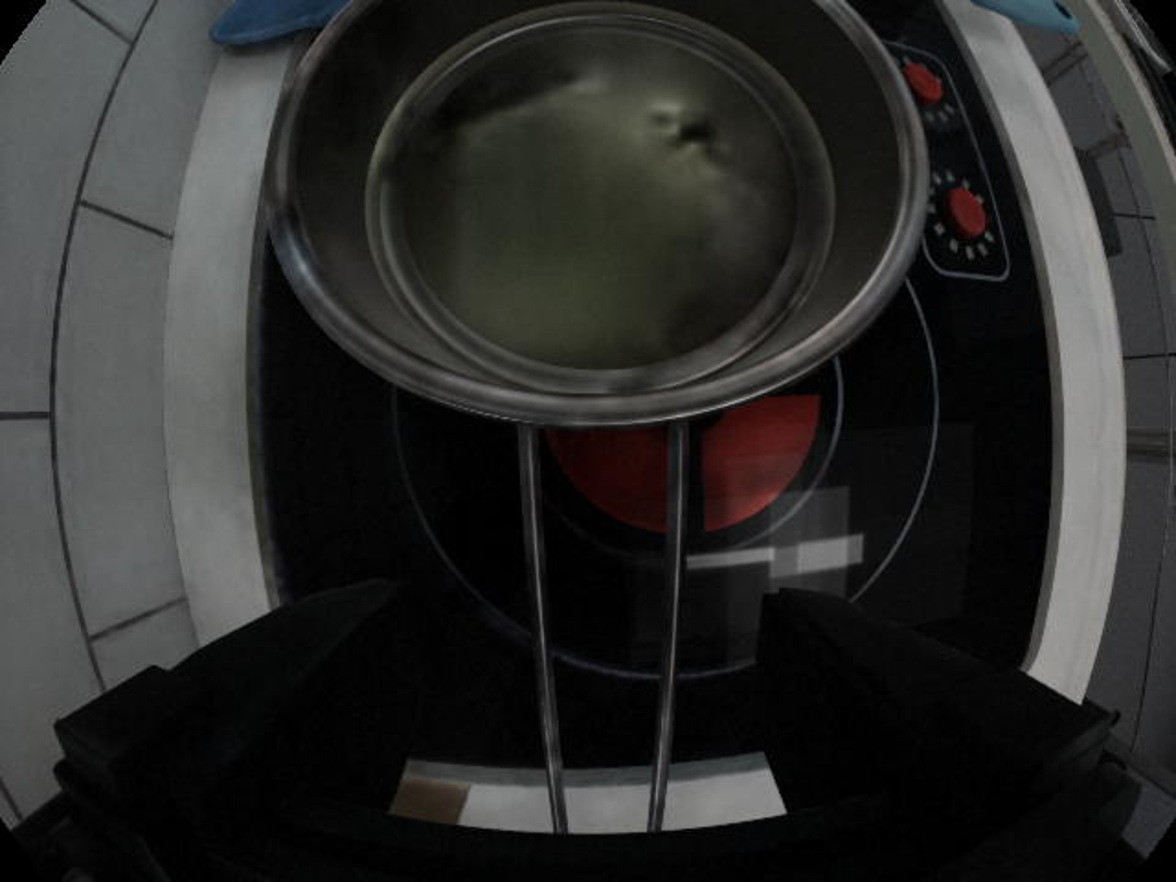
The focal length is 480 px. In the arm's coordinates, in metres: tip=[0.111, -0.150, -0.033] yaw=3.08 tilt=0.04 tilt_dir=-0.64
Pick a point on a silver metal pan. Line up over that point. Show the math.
Silver metal pan: pixel (576, 212)
Spot straight below the gripper: (584, 609)
Offset right in the image: about -0.001 m
Offset up in the image: about 0.071 m
Image right, in the arm's axes = (cos(yaw), sin(yaw)) = (cos(3.08), sin(3.08)) = (-0.998, 0.062)
Image up, in the arm's axes = (-sin(yaw), cos(yaw)) = (-0.062, -0.998)
Move = offset right * image right + offset up * image up = -0.001 * (-0.998, 0.062) + 0.071 * (-0.062, -0.998) = (-0.003, -0.071) m
Goal = tip + move = (0.111, -0.150) + (-0.003, -0.071) = (0.108, -0.221) m
Length of the move = sqrt((-0.003)^2 + (-0.071)^2) = 0.071 m
Lined up to begin with (within 0.02 m)? 0.071 >= 0.02, so no
